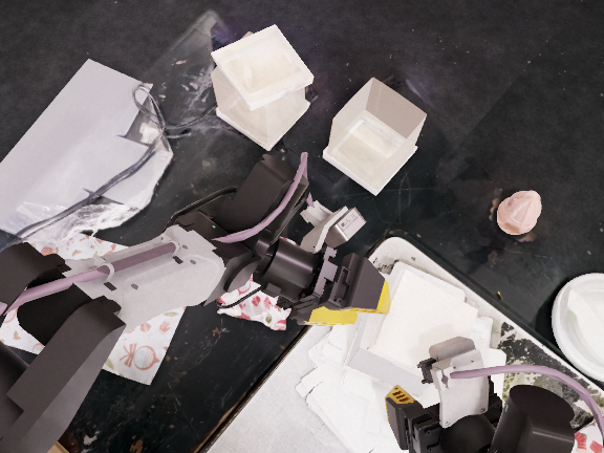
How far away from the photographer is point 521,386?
0.598m

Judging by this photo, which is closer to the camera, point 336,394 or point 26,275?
point 26,275

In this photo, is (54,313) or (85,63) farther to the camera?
(85,63)

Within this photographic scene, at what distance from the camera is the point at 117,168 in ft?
3.101

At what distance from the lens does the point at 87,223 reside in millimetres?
907

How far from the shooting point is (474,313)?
2.494 feet

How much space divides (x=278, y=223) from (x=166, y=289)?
19.4 cm

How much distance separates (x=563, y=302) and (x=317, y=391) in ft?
1.203

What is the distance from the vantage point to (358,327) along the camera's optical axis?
82.8cm

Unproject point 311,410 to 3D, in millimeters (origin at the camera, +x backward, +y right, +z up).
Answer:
(-810, 12, -227)

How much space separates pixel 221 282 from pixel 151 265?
11.7cm

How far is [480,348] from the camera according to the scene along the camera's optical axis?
0.848 metres

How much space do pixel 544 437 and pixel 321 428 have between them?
32.5 centimetres

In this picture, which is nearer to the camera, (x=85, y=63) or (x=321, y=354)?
(x=321, y=354)

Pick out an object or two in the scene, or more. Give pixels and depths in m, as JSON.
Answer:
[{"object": "clear box", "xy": [380, 170], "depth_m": 0.903}, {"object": "white box lid", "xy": [258, 57], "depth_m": 0.918}, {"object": "flat white cardboard", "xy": [349, 407], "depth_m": 0.809}, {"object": "grey plastic packaging", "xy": [104, 111], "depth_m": 0.982}]

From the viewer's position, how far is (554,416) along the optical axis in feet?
1.835

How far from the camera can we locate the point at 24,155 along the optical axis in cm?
94.2

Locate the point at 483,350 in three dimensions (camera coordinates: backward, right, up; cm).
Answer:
(-84.7, 23.5, -16.0)
